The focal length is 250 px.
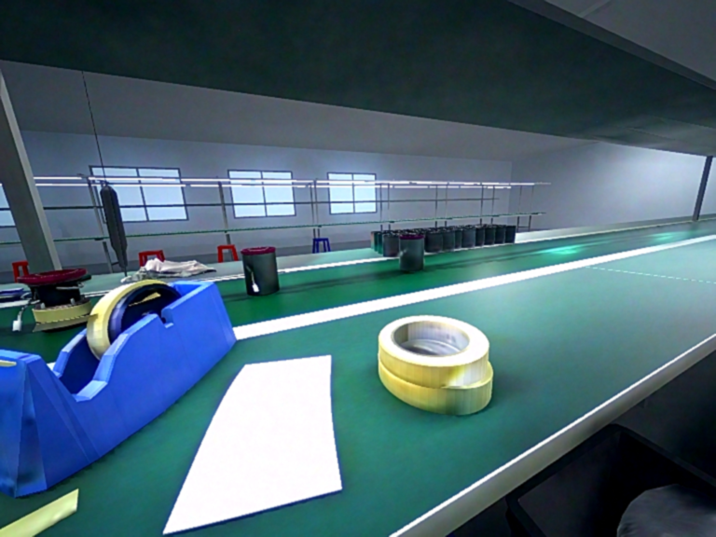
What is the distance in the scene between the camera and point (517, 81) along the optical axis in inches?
27.98

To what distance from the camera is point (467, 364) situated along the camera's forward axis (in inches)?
7.84

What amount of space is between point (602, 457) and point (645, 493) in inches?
2.88

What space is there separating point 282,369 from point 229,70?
0.710 metres

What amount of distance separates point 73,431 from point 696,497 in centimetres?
95.5

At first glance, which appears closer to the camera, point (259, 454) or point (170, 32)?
point (259, 454)

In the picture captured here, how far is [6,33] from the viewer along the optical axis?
45.6 cm

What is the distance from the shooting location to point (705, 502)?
18.19 inches

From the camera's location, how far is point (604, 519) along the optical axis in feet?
2.073

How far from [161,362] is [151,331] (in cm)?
3.0

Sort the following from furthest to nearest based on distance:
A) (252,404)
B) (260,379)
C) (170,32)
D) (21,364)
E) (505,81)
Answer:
(505,81) > (170,32) > (260,379) > (252,404) > (21,364)

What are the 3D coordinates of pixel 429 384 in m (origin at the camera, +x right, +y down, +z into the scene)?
(0.059, 0.096, 0.204)

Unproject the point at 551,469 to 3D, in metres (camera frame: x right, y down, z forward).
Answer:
(0.394, 0.409, 0.504)

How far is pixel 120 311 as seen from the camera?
0.219m

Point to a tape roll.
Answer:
(450, 374)

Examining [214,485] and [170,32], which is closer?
[214,485]

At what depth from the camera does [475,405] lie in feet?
0.676

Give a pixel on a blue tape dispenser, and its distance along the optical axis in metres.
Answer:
(101, 411), 0.187 metres

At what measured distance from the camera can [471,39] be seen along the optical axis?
52.8 centimetres

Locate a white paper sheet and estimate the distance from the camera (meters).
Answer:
(275, 457), 0.175 meters
